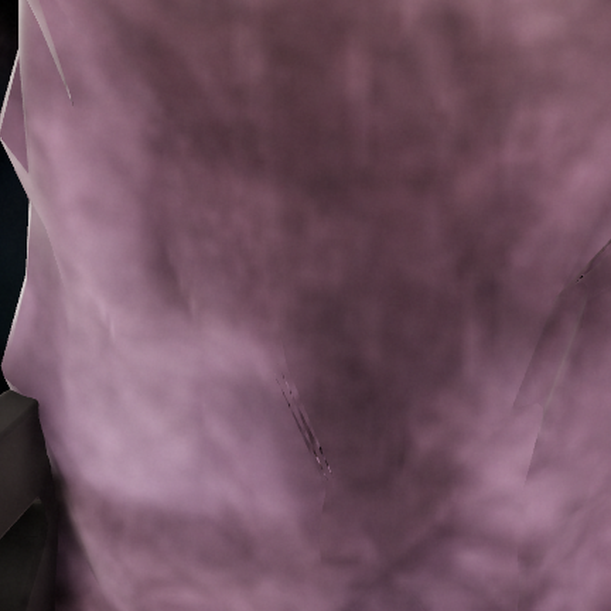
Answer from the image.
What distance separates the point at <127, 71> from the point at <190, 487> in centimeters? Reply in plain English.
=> ~3.7 centimeters
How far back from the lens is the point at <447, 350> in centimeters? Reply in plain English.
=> 8.6 centimeters or so.
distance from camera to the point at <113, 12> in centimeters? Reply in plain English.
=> It's roughly 8.5 centimeters from the lens.
